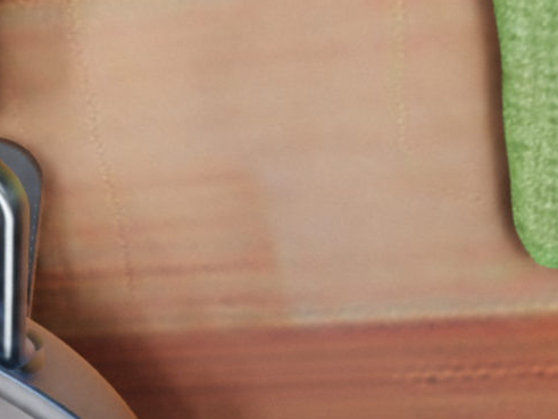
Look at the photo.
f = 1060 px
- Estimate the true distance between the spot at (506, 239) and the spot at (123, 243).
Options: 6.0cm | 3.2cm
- 6.0cm
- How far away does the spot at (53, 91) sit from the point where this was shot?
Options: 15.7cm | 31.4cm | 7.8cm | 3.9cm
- 15.7cm
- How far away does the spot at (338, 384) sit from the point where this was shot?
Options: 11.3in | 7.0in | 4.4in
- 7.0in
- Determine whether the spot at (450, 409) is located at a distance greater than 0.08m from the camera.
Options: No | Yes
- Yes
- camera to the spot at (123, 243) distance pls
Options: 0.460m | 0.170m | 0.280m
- 0.170m
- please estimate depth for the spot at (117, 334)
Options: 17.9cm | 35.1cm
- 17.9cm
